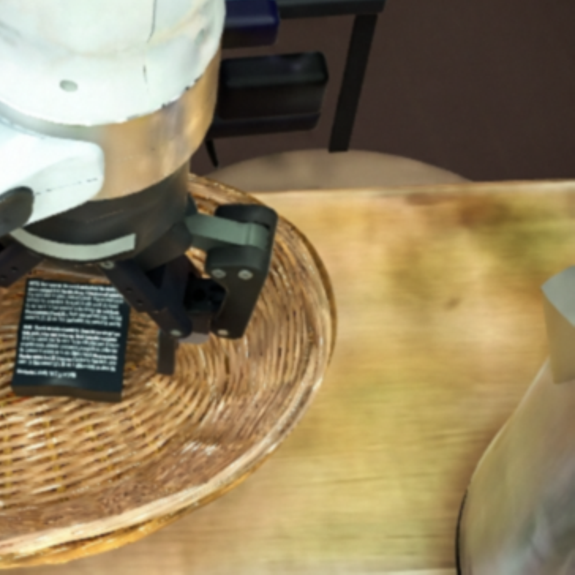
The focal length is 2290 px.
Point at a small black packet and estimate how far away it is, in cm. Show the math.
Position in the image: (49, 349)
Opposite edges: (65, 396), (76, 283)
Apparent size = √((76 - 65)² + (396 - 283)²) = 114 px
Actual size ≈ 4.7 cm
Depth = focal length × actual size / apparent size = 2290 × 4.7 / 114 = 94.4 cm
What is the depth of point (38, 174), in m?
0.705
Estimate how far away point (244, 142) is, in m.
2.158
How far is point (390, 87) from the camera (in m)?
2.200
